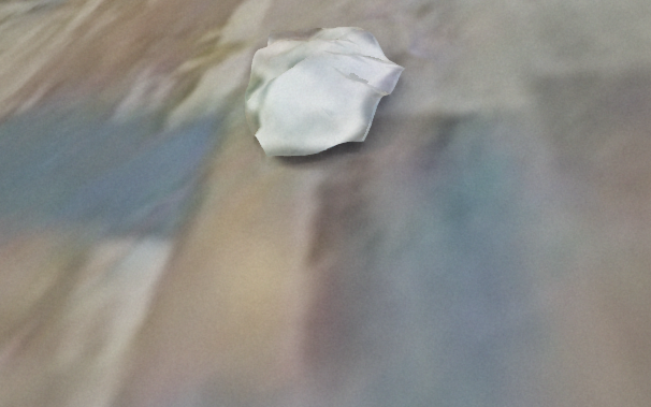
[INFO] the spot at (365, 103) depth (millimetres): 211
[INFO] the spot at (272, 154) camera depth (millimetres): 202
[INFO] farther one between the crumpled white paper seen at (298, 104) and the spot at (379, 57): spot at (379, 57)
